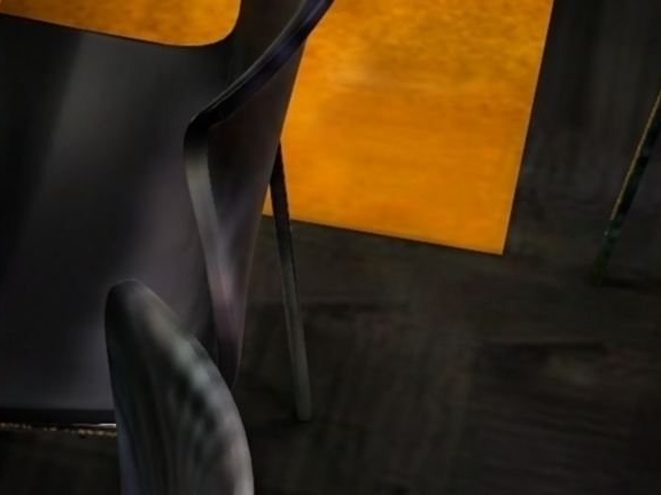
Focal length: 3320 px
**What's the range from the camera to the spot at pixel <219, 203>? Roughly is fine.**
The depth is 2.1 m.

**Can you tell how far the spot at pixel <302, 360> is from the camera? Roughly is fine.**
Approximately 2.9 m.

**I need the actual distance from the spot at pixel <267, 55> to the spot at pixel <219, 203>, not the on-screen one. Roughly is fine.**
It comes to 0.1 m.

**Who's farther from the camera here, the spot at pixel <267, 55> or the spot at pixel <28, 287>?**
The spot at pixel <28, 287> lies farther out.

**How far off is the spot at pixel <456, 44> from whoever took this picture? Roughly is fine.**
3.4 m.

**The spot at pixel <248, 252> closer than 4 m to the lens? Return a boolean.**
true

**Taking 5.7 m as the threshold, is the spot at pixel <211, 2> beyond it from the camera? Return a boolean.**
false

